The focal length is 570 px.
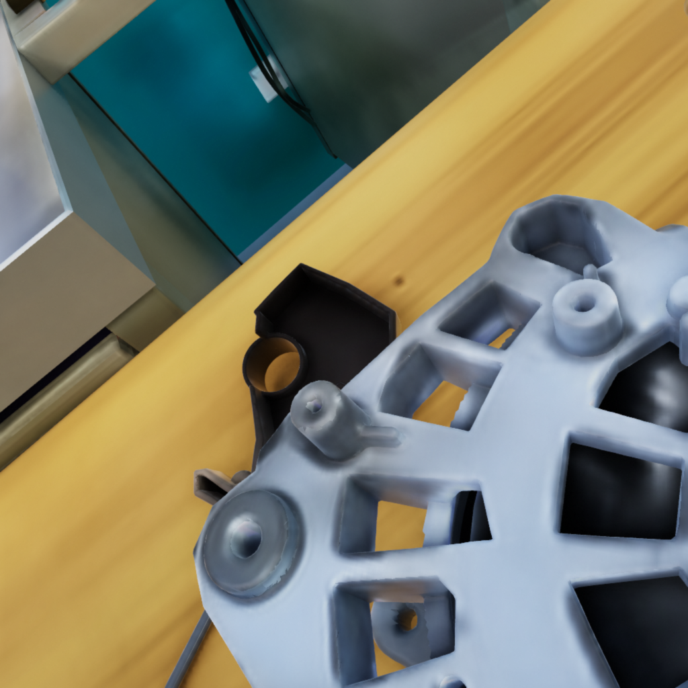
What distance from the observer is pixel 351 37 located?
790 mm

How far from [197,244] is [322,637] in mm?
706

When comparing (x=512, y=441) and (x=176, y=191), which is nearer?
(x=512, y=441)

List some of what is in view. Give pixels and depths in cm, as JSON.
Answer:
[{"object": "through bolt", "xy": [183, 664], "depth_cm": 21.2}]

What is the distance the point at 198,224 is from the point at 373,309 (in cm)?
81.2

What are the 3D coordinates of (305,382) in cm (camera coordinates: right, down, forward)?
(-1.7, 1.7, 24.4)

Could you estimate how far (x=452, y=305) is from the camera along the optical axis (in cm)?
11.1

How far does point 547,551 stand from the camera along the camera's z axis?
3.15 inches

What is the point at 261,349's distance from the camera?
0.25 meters

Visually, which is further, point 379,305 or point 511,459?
point 379,305

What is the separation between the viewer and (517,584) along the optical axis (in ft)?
0.26

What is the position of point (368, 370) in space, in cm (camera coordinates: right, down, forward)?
(0.5, 0.5, 11.1)

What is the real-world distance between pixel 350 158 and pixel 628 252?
1.27 m

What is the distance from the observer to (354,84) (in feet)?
3.00

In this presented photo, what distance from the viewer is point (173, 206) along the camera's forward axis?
0.82m

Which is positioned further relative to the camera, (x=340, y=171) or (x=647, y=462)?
(x=340, y=171)

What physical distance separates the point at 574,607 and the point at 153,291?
30.0 centimetres

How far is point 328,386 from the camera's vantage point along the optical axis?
0.10m
